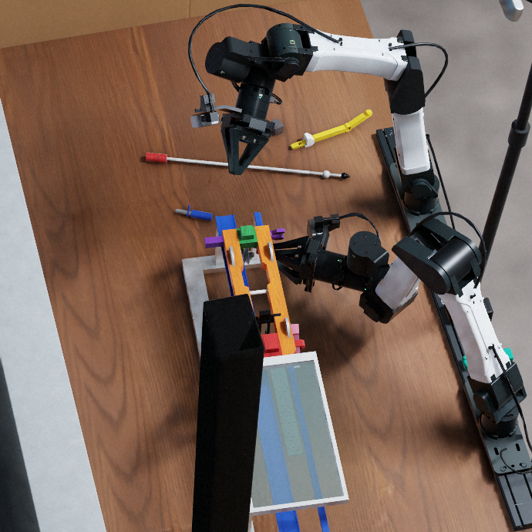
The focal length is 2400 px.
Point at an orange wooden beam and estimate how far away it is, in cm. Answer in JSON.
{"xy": [228, 237], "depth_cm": 432.4}
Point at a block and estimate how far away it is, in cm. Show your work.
Pixel: (250, 237)
Opposite edges: (245, 225), (249, 248)
Size in pixels = √((249 − 245)² + (248 − 225)²) = 23 px
Real size ≈ 4.2 cm
Distance from the camera = focal length × real size ÷ size in pixels = 2400 × 4.2 ÷ 23 = 438.3 cm
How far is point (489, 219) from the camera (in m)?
4.20
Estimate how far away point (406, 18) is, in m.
5.85
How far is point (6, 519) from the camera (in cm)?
372.1
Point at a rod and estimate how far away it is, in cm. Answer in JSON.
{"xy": [163, 159], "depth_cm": 461.5}
